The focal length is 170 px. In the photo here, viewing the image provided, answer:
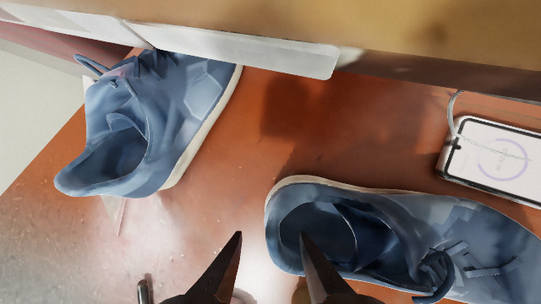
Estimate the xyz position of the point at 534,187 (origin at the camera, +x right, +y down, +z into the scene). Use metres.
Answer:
(0.286, 0.039, 0.185)

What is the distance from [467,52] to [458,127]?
0.22 metres

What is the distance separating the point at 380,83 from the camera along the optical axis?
0.22m

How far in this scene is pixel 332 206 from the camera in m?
0.19

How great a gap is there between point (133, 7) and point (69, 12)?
0.117ft

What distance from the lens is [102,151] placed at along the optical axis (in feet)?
0.66

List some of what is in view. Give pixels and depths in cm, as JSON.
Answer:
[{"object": "white cable", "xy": [450, 104], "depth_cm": 12.6}, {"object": "blue sneaker", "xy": [145, 132], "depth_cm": 18.4}, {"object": "black marker pen", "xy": [144, 290], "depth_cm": 25.9}]

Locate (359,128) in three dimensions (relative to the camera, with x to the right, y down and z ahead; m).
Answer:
(0.119, -0.031, 0.227)

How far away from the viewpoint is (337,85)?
23.3cm

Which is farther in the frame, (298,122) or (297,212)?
(298,122)

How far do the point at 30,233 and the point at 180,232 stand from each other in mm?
306

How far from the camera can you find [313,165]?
0.24 m

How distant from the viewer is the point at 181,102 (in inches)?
7.54

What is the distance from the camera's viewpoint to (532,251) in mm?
139

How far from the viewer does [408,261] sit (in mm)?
118

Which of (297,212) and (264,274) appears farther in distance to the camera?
(264,274)

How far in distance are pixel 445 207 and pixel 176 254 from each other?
34.2 cm

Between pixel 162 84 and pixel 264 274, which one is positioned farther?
pixel 264 274
